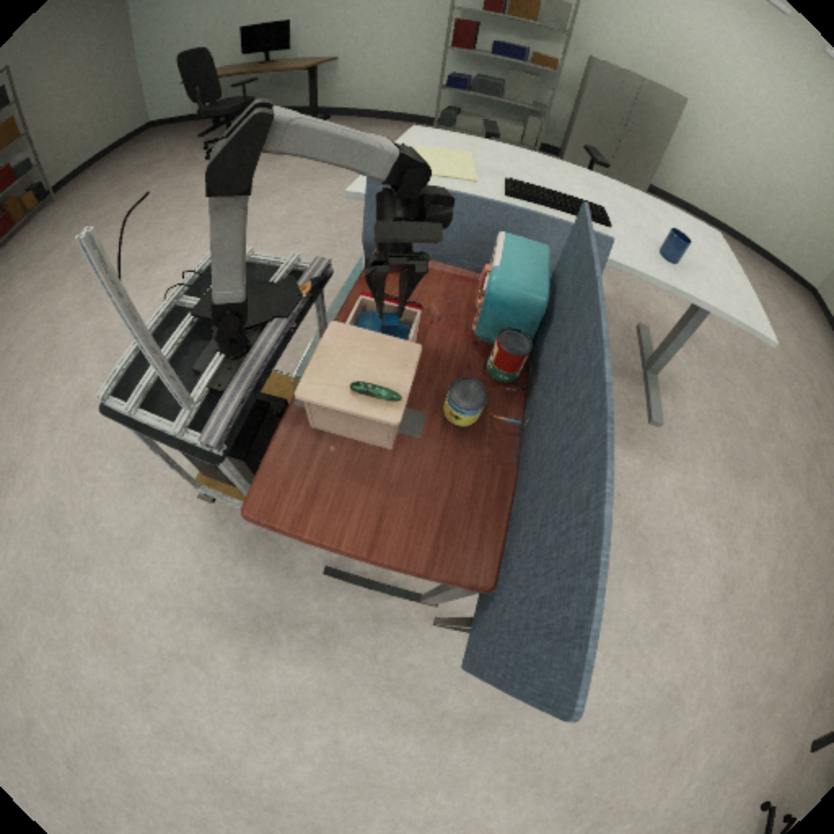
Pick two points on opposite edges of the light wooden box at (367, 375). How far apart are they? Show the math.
Physical size ≈ 17.2 cm
Edge pixels: (351, 437), (380, 332)
Size in pixels = sqrt((380 - 351)^2 + (437 - 332)^2) = 109 px
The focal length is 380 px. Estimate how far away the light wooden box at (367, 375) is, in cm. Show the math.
Depth = focal length * physical size / size in pixels = 380 * 17.2 / 109 = 60.0 cm
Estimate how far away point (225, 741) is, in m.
0.79
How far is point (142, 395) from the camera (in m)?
0.61
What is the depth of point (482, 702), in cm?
94.7
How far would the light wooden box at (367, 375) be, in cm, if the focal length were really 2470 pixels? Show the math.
Depth = focal length * physical size / size in pixels = 2470 * 17.2 / 109 = 389.8 cm
